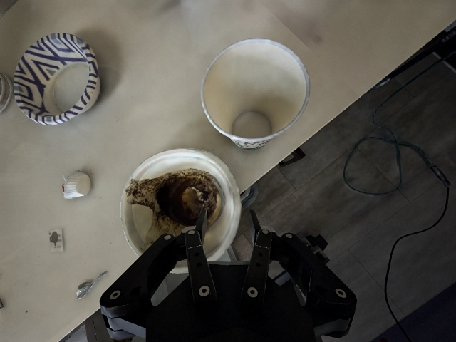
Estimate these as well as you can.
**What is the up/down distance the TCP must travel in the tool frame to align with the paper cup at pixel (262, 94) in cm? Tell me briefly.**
Nudge it 13.8 centimetres up.

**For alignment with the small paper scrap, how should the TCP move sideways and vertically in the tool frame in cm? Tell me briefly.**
Jog 29.9 centimetres left and 9.5 centimetres down.

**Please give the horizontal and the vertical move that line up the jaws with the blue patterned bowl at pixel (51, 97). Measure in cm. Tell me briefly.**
Approximately 32.3 centimetres left and 15.0 centimetres up.

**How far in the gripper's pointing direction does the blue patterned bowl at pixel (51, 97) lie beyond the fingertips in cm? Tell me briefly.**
Estimated 15.4 centimetres.

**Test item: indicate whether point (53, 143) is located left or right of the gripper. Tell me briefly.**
Should be left.

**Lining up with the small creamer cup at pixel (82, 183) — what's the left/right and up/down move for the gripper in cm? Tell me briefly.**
Slide 24.0 centimetres left and 1.0 centimetres up.

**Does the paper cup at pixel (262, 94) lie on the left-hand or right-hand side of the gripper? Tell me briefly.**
Right.

